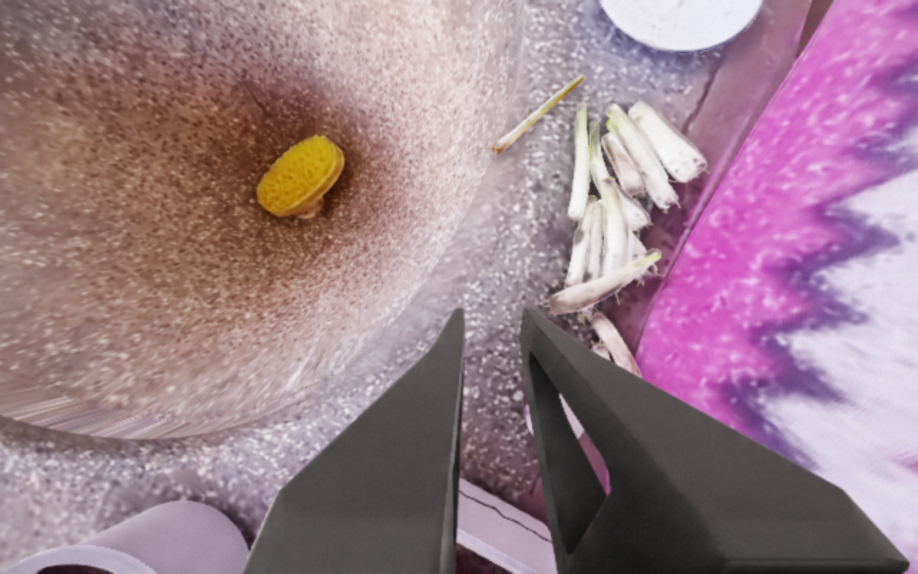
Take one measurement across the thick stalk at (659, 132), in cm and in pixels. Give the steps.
True size: about 5.8 cm
Opposite edges: (635, 103), (697, 177)
Size in pixels = sqrt((697 - 635)^2 + (177 - 103)^2) = 97 px
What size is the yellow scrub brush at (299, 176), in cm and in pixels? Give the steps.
True size: about 12.3 cm
Opposite edges: (265, 207), (336, 145)
Size in pixels = sqrt((336 - 265)^2 + (207 - 145)^2) = 94 px
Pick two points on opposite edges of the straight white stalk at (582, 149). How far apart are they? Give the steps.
True size: about 7.4 cm
Opposite edges: (576, 220), (586, 106)
Size in pixels = sqrt((586 - 576)^2 + (220 - 106)^2) = 114 px
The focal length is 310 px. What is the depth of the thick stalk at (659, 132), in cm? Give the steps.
Depth = focal length * true size / size in pixels = 310 * 5.8 / 97 = 18.5 cm
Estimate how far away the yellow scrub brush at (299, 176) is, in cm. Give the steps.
Depth = focal length * true size / size in pixels = 310 * 12.3 / 94 = 40.6 cm
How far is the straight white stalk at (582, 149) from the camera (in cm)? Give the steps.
Depth = focal length * true size / size in pixels = 310 * 7.4 / 114 = 20.1 cm
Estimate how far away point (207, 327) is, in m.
0.303
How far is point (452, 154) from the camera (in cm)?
29.8
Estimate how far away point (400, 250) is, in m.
0.323
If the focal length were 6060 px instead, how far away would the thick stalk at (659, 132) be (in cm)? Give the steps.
Depth = focal length * true size / size in pixels = 6060 * 5.8 / 97 = 362.4 cm
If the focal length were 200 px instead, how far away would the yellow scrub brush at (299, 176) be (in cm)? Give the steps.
Depth = focal length * true size / size in pixels = 200 * 12.3 / 94 = 26.2 cm
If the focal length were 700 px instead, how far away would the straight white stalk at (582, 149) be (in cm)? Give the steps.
Depth = focal length * true size / size in pixels = 700 * 7.4 / 114 = 45.4 cm
